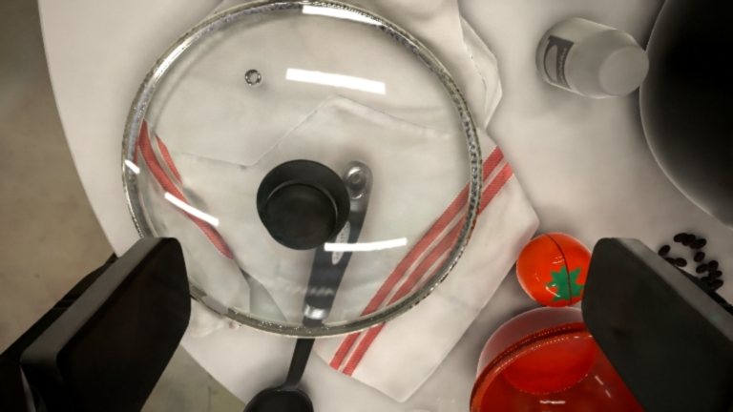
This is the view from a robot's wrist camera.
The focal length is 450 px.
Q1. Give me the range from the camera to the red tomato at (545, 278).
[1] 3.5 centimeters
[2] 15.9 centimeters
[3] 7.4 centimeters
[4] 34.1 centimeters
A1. 4

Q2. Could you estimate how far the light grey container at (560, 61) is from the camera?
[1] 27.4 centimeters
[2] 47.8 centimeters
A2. 1

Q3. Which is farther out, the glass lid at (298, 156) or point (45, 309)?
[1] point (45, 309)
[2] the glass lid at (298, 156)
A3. 1

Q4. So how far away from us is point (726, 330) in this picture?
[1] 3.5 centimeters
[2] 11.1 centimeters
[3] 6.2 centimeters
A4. 3

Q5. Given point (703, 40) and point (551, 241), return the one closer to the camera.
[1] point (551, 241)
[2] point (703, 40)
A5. 2

